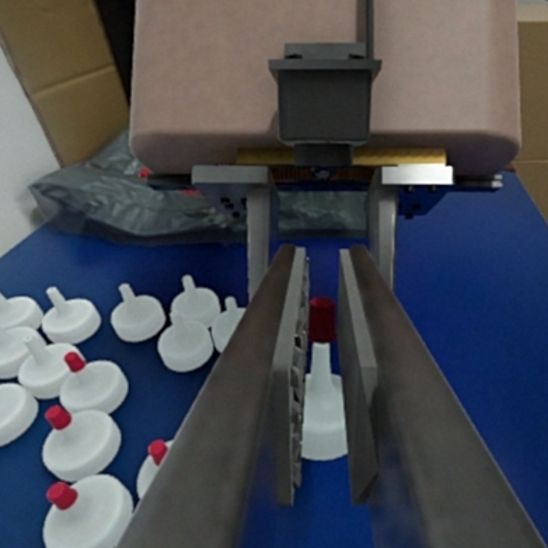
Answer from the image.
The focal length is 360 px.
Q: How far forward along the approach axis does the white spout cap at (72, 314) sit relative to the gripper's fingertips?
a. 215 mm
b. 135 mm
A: b.
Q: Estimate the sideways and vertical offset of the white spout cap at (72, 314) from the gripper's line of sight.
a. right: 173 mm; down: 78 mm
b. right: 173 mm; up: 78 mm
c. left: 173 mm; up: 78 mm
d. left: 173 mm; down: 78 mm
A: d.
